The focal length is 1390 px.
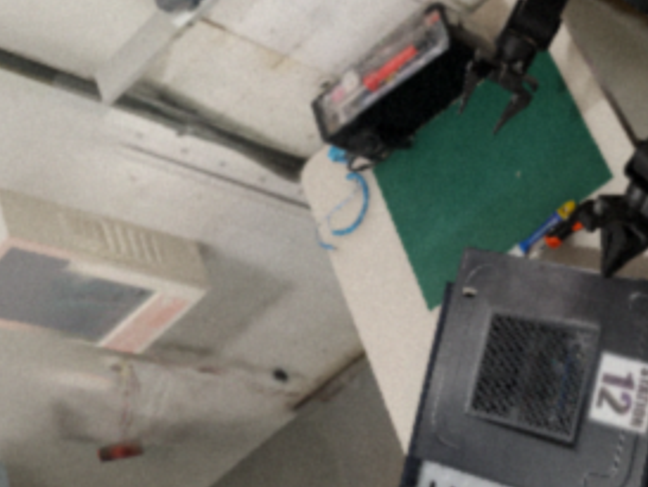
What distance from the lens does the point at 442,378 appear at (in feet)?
6.812

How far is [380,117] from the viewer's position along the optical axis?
2368mm

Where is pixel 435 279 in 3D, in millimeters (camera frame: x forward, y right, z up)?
(2342, 188, -60)

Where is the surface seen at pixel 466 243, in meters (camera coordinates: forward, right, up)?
(2.312, 0.238, 0.000)

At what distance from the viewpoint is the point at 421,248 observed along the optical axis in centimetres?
237.7

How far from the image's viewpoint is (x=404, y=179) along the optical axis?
7.989 ft

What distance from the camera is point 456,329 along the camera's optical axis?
2.078 metres

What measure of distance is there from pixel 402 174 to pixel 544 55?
13.26 inches

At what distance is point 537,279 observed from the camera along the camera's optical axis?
6.549 feet

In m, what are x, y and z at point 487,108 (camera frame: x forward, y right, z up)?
(2.340, 0.278, 0.229)

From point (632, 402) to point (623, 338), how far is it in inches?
3.49

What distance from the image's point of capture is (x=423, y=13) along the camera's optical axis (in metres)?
2.289

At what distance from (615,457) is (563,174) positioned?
1.741 feet

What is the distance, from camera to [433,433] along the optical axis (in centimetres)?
206.7

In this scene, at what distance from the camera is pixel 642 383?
1844 millimetres
